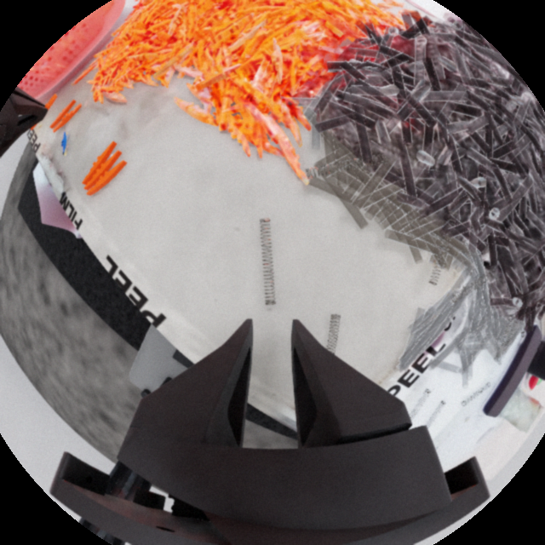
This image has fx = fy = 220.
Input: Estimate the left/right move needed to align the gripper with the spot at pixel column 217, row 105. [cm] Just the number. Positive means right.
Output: -4.3
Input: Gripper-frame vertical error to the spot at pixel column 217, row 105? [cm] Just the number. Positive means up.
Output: 13.4
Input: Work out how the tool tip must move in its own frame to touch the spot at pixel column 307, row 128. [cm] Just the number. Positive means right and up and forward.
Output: [2.6, 11.2, 8.3]
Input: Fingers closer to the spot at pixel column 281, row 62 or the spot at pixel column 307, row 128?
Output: spot at pixel column 307, row 128
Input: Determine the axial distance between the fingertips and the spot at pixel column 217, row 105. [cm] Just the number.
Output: 8.6
